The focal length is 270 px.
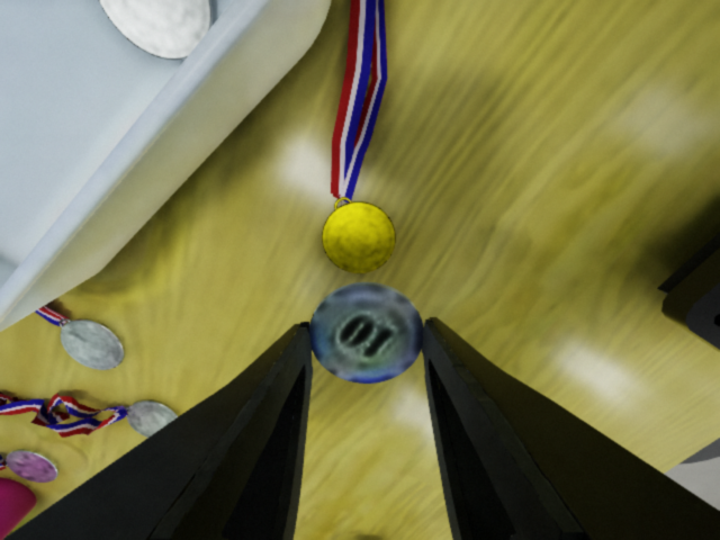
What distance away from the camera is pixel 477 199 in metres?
0.13

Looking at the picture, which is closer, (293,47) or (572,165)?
(293,47)

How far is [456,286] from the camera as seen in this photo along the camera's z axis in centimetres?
14.7

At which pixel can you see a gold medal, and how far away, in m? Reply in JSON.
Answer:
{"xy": [358, 235], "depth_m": 0.135}

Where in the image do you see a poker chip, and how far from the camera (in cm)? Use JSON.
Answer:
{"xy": [366, 342], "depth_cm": 9.6}

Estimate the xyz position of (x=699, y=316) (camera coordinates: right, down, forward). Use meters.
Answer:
(0.137, 0.019, 0.111)

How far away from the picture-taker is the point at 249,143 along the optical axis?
0.407 ft

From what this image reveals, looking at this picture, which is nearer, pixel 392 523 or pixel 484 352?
pixel 484 352

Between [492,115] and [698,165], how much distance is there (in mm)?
96

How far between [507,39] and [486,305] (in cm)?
11.8

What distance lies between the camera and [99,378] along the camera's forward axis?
17.8 centimetres

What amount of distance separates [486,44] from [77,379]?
29.2cm

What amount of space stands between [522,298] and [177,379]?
214 mm

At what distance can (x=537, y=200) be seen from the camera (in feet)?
0.42

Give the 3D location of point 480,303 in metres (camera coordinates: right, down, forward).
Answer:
(0.066, 0.018, 0.150)

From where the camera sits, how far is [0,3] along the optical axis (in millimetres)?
107

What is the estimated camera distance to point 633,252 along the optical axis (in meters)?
0.14

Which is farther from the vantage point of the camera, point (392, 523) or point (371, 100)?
point (392, 523)

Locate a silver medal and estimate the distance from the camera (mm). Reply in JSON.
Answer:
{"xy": [97, 339], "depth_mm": 163}

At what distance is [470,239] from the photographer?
0.14 metres
